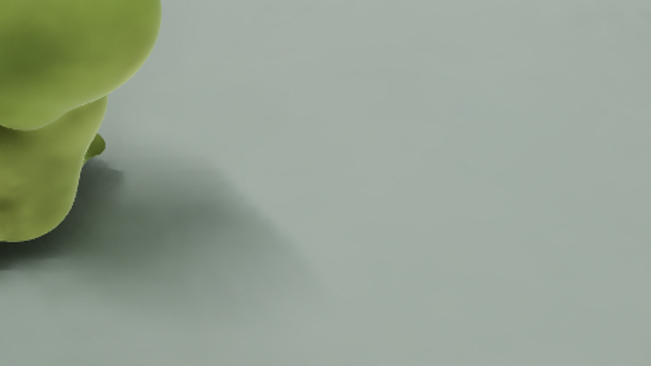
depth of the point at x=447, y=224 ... 60.2 cm.
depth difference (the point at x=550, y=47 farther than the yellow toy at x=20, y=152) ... 8.7 cm.
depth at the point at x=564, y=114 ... 63.5 cm.
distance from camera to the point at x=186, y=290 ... 58.0 cm.
